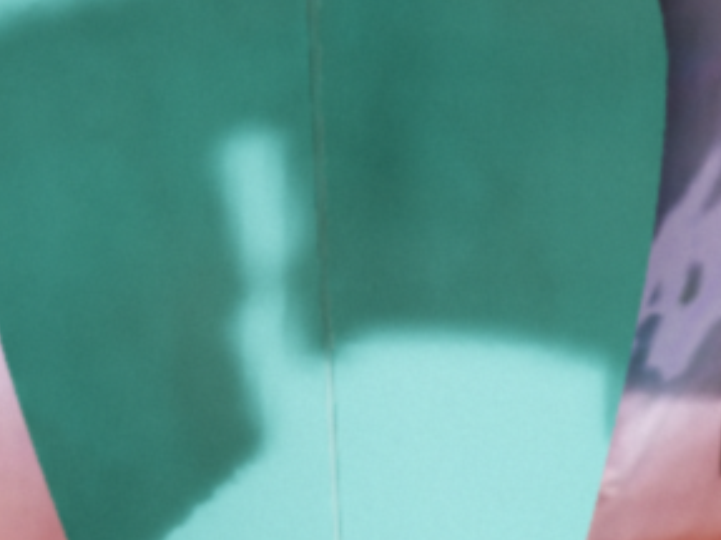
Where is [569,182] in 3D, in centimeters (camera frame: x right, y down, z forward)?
(2.4, -1.0, 10.6)

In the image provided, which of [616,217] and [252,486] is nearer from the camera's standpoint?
[616,217]

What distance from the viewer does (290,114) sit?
0.102 metres

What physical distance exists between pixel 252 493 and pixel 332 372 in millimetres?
23

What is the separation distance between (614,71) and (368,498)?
2.85 inches

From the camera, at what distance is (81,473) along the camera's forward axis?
0.365ft

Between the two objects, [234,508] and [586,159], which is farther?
[234,508]

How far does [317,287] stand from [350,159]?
1.8cm

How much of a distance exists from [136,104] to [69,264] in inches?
0.77

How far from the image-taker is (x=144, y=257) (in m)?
0.104

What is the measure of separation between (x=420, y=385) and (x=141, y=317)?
0.132 ft

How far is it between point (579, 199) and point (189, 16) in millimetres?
49

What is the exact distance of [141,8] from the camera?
0.089 m

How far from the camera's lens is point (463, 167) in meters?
0.107

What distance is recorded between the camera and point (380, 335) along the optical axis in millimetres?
120

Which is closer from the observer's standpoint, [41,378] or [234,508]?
[41,378]

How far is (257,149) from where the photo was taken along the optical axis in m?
0.103

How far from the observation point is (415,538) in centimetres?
14.0

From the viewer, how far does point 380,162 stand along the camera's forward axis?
10.7cm

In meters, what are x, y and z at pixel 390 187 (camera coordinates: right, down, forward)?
(0.004, -0.010, 0.109)

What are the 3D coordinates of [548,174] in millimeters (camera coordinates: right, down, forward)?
(22, -11, 106)
